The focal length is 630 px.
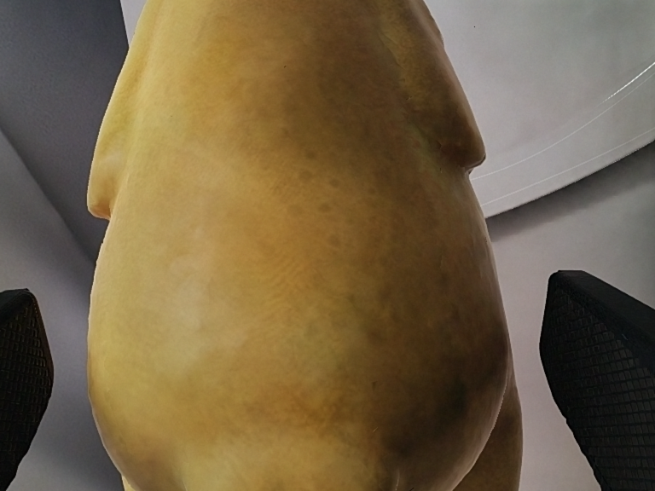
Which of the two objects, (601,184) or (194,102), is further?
(601,184)

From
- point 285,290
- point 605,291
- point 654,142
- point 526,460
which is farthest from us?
point 526,460

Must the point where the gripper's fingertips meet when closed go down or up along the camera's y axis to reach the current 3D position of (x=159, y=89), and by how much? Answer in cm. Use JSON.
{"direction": "up", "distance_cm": 4.4}

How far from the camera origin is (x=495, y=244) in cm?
33.5

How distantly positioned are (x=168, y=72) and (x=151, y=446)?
0.212ft

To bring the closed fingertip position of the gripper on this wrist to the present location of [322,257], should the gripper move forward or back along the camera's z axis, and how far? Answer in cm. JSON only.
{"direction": "back", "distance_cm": 3.2}

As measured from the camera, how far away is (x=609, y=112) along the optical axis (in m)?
0.27

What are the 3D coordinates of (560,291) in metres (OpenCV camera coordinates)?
(0.044, 0.009, 0.119)

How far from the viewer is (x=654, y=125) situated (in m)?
0.25

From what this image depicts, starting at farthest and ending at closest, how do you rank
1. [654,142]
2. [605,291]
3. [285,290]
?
[654,142] > [605,291] > [285,290]

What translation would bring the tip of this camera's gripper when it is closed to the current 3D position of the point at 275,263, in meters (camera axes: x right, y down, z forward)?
(-0.003, -0.013, -0.033)

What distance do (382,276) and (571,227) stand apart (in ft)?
0.78

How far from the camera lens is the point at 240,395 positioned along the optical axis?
87 mm

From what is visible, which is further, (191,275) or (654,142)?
(654,142)

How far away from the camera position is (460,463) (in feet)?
0.33

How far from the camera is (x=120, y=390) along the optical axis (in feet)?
0.32

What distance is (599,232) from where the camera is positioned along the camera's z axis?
295 mm

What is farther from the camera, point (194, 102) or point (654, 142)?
point (654, 142)

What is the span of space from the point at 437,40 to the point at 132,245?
0.07 metres

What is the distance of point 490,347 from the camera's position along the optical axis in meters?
0.11

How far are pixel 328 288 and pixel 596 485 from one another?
0.946ft

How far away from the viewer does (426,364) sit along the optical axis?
0.303 feet

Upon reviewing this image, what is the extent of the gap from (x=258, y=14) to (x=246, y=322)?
0.183ft

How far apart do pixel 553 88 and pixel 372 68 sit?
0.688ft

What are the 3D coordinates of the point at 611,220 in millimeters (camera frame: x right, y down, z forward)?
(131, -12, 290)

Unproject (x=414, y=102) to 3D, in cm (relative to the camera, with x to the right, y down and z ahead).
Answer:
(1.6, -2.5, 11.2)

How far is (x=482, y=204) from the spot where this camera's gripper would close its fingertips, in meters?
0.21
